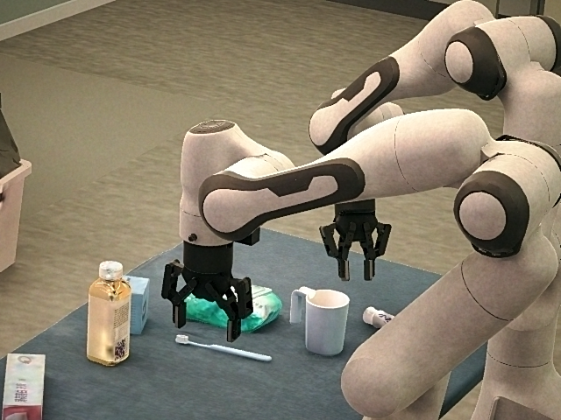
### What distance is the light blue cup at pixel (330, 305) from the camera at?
Looks like 3.82 meters.

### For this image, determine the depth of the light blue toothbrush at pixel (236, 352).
The camera is 3.77 meters from the light blue toothbrush at pixel (236, 352).

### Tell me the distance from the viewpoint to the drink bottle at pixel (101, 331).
That's 3.68 meters.

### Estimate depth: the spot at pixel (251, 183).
Depth: 2.92 meters.

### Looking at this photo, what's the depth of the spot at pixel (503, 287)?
I'd say 2.85 meters.

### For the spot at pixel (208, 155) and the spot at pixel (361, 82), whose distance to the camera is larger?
It would be the spot at pixel (361, 82).

